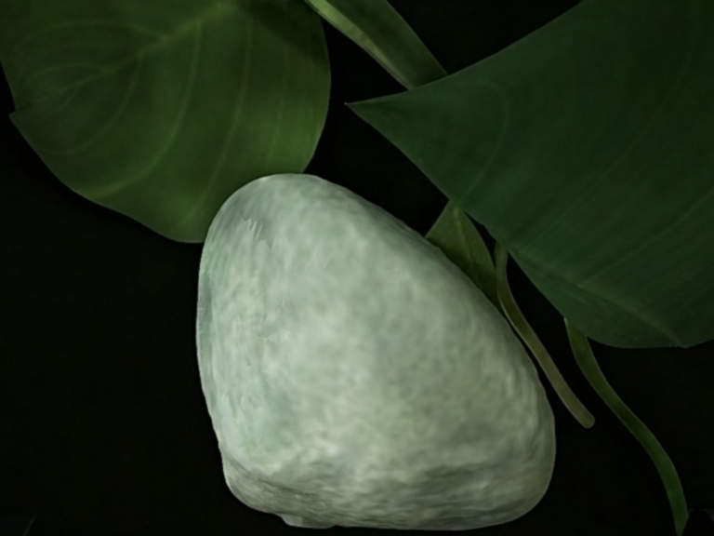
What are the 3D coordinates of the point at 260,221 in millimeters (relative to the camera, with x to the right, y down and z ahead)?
(-16, -8, 112)

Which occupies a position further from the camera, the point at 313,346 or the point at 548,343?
the point at 548,343

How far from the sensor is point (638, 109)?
9.3cm

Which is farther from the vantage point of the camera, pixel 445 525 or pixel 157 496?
pixel 157 496

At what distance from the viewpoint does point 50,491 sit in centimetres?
16.4

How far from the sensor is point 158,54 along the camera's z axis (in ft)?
0.406

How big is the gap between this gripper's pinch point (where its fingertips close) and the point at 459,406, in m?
0.019

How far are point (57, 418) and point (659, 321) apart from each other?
132 millimetres

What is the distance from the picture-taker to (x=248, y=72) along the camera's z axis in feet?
0.421

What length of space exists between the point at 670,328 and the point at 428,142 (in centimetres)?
5.5

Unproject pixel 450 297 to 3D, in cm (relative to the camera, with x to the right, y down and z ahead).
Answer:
(1.5, 0.5, 10.7)

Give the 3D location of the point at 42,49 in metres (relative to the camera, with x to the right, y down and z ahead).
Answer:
(-0.056, -0.039, 0.120)

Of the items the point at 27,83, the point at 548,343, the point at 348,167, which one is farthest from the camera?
the point at 548,343

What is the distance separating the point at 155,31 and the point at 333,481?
8.5cm

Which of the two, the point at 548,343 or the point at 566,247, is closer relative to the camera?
the point at 566,247

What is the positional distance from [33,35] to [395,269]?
7.6cm

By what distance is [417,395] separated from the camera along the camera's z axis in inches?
4.13

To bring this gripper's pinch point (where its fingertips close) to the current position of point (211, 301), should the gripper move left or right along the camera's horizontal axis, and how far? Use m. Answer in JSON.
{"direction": "left", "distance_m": 0.027}

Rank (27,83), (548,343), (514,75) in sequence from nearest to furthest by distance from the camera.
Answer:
(514,75)
(27,83)
(548,343)

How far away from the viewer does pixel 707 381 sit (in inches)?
8.12

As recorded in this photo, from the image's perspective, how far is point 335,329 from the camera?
0.103 m

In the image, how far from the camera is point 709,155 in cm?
10.1

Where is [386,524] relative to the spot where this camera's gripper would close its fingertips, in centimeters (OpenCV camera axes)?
(0.4, 1.4, 1.8)

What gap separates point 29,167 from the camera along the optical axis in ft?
0.450

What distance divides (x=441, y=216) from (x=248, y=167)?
0.143 feet

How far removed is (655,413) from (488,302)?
0.392ft

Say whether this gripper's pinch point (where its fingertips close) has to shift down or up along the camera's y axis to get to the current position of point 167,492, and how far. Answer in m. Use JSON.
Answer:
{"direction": "down", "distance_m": 0.025}
